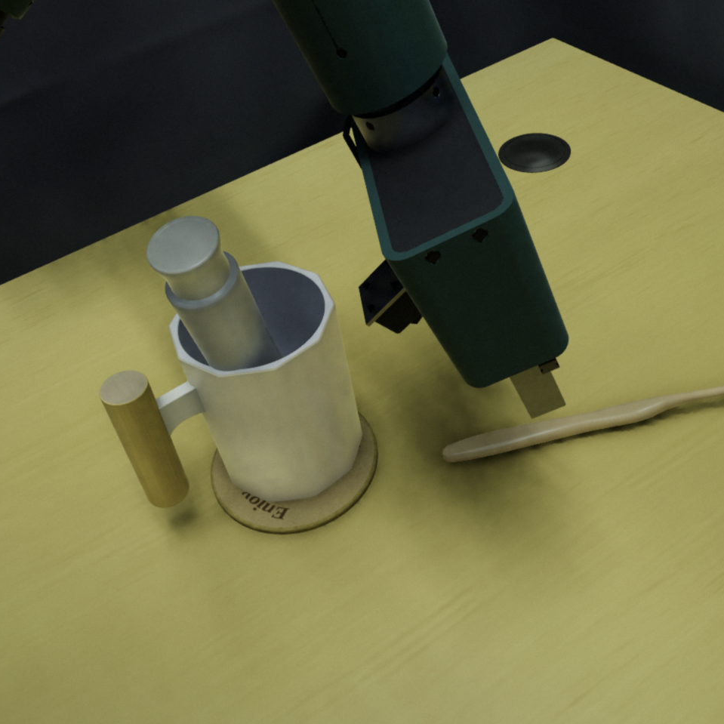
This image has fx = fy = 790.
Query: At what distance from the camera does the white mug @ (264, 426) appear?
Result: 15.6 in or so.
Query: distance camera the white toothpaste tube @ (222, 327)
Result: 13.5 in, roughly.
Query: Which object, point (606, 143) or the round coaster @ (306, 512), has more distance to the camera?
Result: Point (606, 143) is more distant.
Query: How far does the camera sit from point (577, 143)?
Result: 25.9 in, roughly.
Query: Hey, which is nearer the camera, point (279, 3) or point (141, 506)?
Result: Going with point (279, 3).
Query: I want the one farther from the camera, point (623, 7) or point (372, 313).
Result: Point (623, 7).
